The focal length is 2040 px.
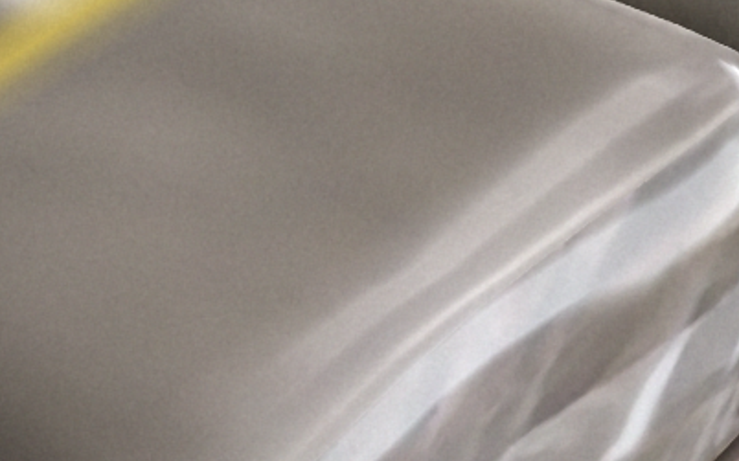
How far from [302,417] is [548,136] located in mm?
58

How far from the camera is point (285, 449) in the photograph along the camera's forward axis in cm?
22.8

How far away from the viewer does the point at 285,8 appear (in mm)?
291

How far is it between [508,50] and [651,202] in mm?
31

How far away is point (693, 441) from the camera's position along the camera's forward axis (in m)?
0.294

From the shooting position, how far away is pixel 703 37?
0.288 m

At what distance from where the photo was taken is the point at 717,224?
27.6 centimetres

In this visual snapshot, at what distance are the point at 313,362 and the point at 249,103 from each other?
0.053 metres

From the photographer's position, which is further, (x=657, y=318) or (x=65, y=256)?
(x=657, y=318)

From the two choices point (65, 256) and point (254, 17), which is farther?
point (254, 17)

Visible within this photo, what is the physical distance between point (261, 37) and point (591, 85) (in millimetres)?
47

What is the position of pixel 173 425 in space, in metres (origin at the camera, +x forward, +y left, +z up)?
(0.228, 0.022, -0.022)

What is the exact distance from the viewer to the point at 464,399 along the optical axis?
24.7cm

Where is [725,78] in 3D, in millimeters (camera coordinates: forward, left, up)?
(279, -49, 21)

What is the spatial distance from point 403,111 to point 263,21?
30 millimetres

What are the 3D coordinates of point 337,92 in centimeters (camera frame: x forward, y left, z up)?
(27.6, 0.4, 1.9)

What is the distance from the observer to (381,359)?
23.8 centimetres

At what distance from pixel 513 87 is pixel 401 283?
0.043 meters

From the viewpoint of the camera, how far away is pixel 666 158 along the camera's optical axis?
0.883 ft

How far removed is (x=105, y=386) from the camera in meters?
0.233
